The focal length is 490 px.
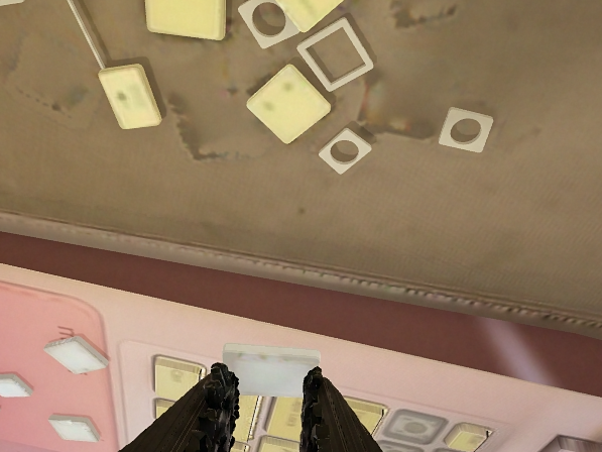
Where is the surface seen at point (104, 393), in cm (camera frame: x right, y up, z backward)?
(-6.7, -5.7, -17.0)

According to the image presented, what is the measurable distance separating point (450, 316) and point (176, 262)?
0.085 metres

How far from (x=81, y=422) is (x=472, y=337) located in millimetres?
141

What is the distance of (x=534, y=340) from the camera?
149mm

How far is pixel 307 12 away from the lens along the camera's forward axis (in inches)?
3.67

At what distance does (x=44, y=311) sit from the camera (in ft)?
0.468

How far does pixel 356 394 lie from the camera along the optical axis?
0.149 meters

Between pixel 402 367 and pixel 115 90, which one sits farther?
pixel 402 367

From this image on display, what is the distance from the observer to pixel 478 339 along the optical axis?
144mm

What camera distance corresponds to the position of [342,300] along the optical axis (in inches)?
5.80

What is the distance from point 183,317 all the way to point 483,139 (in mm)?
90

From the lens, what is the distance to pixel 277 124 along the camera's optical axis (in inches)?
4.40

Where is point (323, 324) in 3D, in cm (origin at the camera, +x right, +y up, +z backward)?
(0.6, -2.7, -13.6)

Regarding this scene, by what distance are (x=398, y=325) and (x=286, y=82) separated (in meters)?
0.077

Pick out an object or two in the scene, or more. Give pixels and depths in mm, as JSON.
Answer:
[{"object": "white square slab", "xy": [251, 362], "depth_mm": 86}, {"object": "square plate", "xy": [365, 145], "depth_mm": 114}]

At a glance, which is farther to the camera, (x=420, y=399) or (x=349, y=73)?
(x=420, y=399)

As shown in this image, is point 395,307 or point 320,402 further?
point 395,307

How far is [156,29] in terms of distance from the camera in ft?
0.327
